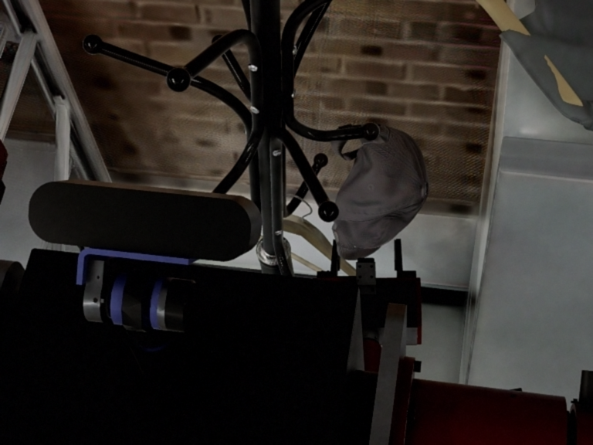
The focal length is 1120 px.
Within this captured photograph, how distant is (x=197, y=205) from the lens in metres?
0.760

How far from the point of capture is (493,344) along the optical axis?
1.532 meters

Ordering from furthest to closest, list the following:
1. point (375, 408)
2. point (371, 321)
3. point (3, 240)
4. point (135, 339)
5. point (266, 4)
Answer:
1. point (3, 240)
2. point (371, 321)
3. point (266, 4)
4. point (375, 408)
5. point (135, 339)

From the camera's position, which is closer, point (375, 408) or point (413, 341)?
point (375, 408)

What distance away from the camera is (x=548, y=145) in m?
1.163

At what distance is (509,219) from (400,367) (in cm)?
34.8

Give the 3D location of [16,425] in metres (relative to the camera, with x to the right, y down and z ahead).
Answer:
(-0.219, 0.159, 0.879)

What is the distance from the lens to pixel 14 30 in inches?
77.05

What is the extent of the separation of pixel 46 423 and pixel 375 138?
2.103 ft

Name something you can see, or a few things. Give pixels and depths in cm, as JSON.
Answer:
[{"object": "empty pale hanger", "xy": [293, 222], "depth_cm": 178.8}, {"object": "black coat rack", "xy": [274, 253], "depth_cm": 172.7}, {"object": "grey baseball cap", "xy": [375, 218], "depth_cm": 142.4}]

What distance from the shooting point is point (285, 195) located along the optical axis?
161.3 centimetres

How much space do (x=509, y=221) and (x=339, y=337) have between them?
40.8cm

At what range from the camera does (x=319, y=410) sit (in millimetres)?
866

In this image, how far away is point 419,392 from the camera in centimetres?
93.6

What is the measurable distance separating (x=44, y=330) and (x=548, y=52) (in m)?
0.606

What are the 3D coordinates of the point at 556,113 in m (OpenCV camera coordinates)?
(0.282, -0.119, 1.218)

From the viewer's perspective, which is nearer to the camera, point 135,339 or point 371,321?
point 135,339

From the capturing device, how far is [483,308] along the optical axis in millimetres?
1438
